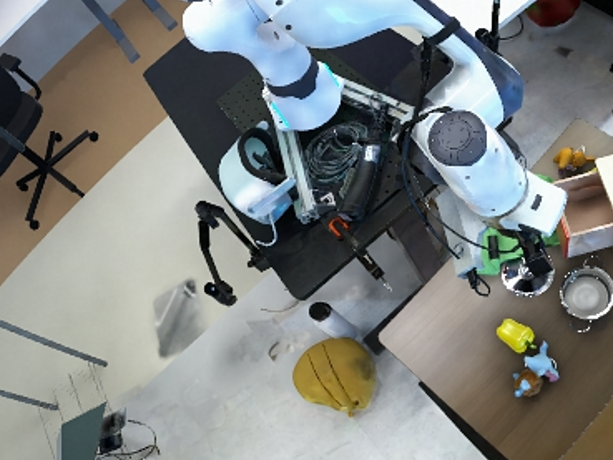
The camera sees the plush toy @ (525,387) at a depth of 78.6 centimetres.
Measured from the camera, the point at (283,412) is 172.6 centimetres away.
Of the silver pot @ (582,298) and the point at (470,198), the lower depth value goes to the point at (470,198).
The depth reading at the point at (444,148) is 56.8 centimetres.
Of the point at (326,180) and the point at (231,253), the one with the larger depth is the point at (231,253).
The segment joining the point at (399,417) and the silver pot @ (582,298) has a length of 87.8 centimetres.
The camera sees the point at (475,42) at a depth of 59.8 centimetres.
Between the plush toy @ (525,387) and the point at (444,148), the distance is 45.9 centimetres.
